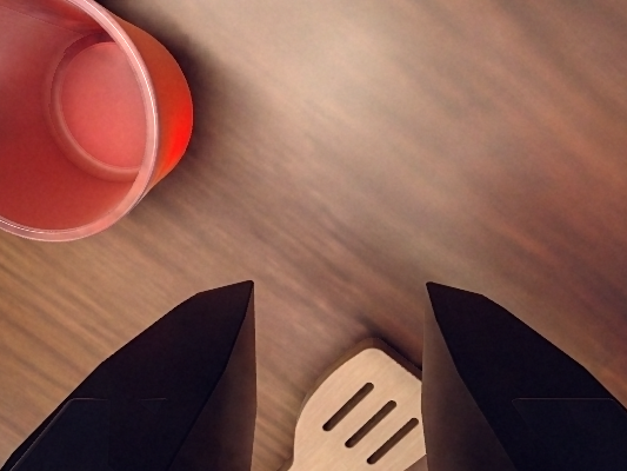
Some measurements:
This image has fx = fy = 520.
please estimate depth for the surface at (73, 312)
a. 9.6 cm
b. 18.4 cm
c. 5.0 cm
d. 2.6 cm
b
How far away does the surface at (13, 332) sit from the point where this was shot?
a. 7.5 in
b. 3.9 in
a
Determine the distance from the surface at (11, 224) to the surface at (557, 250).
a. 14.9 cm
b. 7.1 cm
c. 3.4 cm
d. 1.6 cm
a
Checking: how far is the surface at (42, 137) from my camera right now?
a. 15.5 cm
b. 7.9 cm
a
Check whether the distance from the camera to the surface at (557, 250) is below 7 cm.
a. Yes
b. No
b
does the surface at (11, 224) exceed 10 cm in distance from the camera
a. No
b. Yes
b
